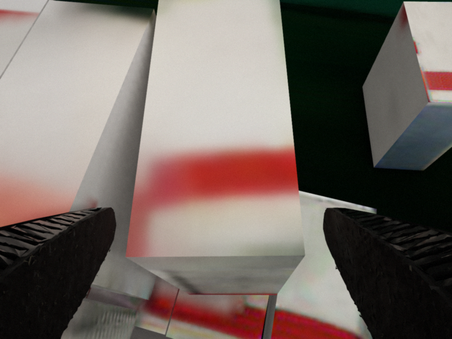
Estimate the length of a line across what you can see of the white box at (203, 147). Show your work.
True span ≈ 6.1 cm
Edges: (139, 147), (294, 147)
Apparent span = 294 − 139 = 155 px
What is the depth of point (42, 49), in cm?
16.1
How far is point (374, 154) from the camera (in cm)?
41.0
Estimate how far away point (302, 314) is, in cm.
22.0
